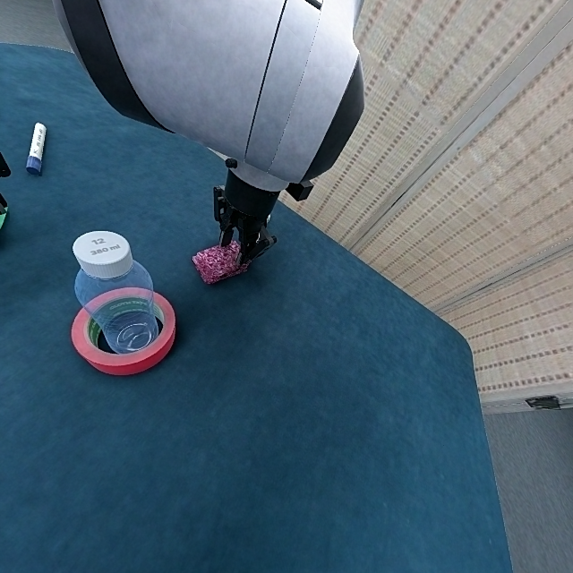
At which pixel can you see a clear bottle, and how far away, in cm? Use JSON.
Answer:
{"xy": [110, 305], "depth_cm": 17.4}

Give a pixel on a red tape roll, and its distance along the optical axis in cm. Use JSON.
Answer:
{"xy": [151, 355], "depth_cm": 24.9}

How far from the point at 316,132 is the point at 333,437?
0.38 metres

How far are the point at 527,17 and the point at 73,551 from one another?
93.4cm

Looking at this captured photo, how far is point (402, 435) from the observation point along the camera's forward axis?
1.233ft

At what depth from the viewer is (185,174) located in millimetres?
514

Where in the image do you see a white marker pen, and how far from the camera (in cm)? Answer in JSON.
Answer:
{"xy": [36, 148], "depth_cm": 37.0}

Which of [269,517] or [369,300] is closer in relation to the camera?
[269,517]

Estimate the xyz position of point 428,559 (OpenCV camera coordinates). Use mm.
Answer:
(194, 373, 292)

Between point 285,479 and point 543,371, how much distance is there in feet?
1.95

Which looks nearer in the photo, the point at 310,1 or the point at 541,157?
the point at 310,1

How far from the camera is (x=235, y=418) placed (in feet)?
0.95

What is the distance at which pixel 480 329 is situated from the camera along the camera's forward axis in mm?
683

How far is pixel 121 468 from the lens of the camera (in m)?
0.22

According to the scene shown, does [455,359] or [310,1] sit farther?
[455,359]

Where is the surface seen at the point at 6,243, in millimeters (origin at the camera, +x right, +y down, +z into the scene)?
(-379, -58, 290)

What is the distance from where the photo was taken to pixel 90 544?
193mm

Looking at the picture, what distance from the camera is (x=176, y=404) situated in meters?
0.27

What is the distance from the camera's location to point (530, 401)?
446 mm

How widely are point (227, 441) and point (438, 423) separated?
0.41 metres
